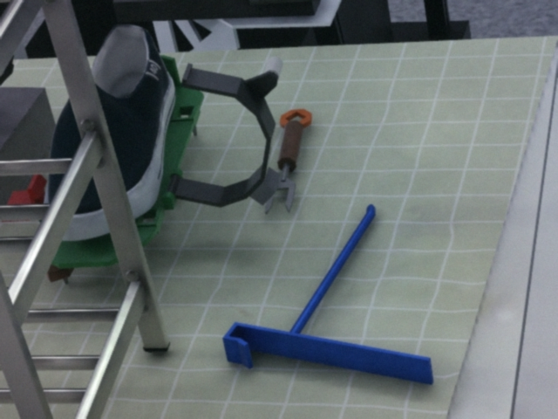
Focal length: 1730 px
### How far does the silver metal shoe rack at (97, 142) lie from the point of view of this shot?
1.28 metres

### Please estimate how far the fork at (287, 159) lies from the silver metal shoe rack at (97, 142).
0.33 metres

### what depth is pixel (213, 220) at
1.55 metres

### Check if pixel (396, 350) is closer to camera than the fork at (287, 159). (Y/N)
Y

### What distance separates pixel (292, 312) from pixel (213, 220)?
0.16 metres

